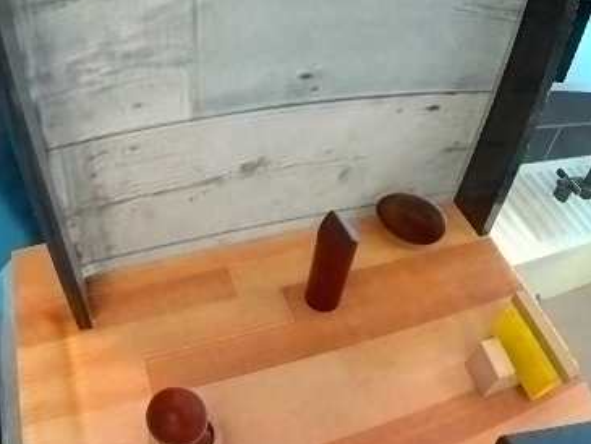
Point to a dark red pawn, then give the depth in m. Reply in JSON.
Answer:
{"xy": [187, 415], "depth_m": 0.214}

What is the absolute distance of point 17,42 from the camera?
20.5cm

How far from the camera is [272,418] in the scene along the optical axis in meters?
0.29

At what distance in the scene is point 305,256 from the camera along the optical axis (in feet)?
1.26

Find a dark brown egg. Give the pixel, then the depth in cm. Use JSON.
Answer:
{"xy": [426, 227], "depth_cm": 37.9}

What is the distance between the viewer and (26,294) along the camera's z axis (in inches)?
12.92

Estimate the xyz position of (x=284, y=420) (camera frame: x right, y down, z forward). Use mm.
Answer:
(-5, 121, 288)

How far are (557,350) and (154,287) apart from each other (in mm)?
280

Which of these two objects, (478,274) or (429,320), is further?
(478,274)

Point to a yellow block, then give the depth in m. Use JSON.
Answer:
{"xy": [541, 383], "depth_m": 0.288}

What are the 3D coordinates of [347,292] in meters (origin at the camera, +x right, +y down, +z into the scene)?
(0.038, 0.051, 0.364)

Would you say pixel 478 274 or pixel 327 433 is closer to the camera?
pixel 327 433

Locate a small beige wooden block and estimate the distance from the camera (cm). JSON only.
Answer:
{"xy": [488, 379], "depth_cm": 30.4}

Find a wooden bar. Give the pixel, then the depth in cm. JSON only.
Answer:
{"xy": [536, 328], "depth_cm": 29.8}

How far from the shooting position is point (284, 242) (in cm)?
39.1

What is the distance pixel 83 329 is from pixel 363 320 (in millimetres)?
196

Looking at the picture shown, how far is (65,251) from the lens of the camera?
0.27 metres

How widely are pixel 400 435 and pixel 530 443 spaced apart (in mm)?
268

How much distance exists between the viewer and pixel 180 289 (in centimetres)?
34.8

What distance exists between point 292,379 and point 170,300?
0.10m

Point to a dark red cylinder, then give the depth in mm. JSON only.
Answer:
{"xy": [321, 290], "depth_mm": 332}

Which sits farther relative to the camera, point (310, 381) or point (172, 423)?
point (310, 381)

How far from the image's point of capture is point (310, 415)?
29.3cm
